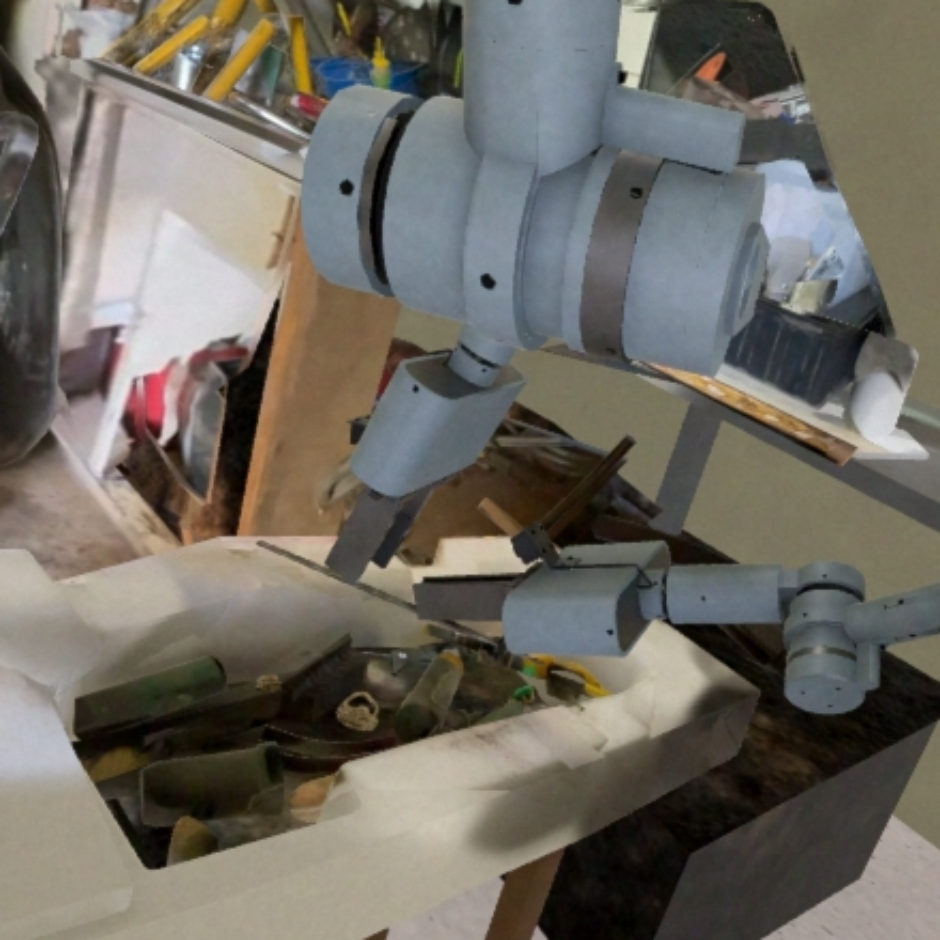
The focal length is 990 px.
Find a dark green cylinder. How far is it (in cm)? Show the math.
Location: (97, 712)
Edge pixels: (72, 722), (224, 671)
Size in pixels = sqrt((224 - 72)^2 + (722 - 671)^2) = 160 px
Physical size ≈ 12.6 cm
Depth = focal length * physical size / size in pixels = 990 * 12.6 / 160 = 78.0 cm
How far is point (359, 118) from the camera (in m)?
0.305
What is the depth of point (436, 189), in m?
0.296
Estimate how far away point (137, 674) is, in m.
0.839
